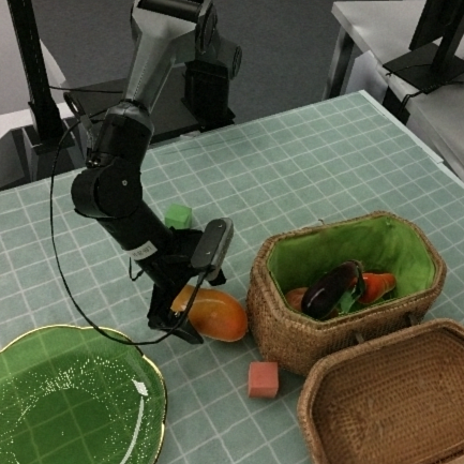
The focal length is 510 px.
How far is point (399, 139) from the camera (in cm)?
108.1
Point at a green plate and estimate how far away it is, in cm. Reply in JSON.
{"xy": [28, 404], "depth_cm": 61.8}
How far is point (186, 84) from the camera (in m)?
1.01
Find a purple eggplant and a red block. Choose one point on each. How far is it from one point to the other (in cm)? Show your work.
Purple eggplant: pixel (338, 283), depth ≈ 67.5 cm
Red block: pixel (266, 372), depth ≈ 65.8 cm
Gap in the image plane ≈ 14.8 cm
Depth gap = 67.5 - 65.8 = 1.7 cm
Total distance = sqrt(gap in the image plane^2 + depth gap^2) = sqrt(14.8^2 + 1.7^2) = 14.9 cm
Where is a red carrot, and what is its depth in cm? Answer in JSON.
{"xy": [372, 290], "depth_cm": 68.9}
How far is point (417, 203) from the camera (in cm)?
96.1
